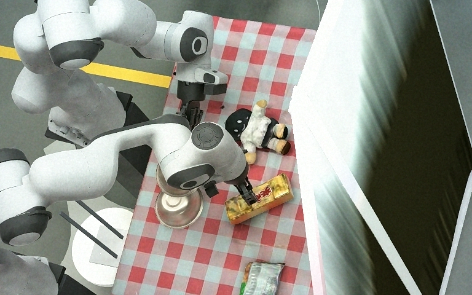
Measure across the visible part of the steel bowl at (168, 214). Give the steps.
Real span ≈ 13.0 cm
Edges: (154, 211), (202, 207)
Apparent span = √((202 - 154)² + (211 - 207)²) = 48 px
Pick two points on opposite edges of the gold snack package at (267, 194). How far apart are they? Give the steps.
Real span ≈ 17.6 cm
Edges: (226, 213), (290, 184)
Apparent span = √((290 - 226)² + (213 - 184)²) = 70 px
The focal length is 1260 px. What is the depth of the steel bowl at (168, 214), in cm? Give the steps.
Depth = focal length × real span / apparent span = 1260 × 13.0 / 48 = 341.2 cm
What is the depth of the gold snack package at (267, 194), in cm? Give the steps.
Depth = focal length × real span / apparent span = 1260 × 17.6 / 70 = 316.8 cm
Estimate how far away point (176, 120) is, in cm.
287.0
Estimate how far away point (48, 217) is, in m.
2.705
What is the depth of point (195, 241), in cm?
320.6
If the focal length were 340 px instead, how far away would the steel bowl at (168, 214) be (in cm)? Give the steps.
Depth = focal length × real span / apparent span = 340 × 13.0 / 48 = 92.1 cm
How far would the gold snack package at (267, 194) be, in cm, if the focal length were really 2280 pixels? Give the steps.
Depth = focal length × real span / apparent span = 2280 × 17.6 / 70 = 573.3 cm
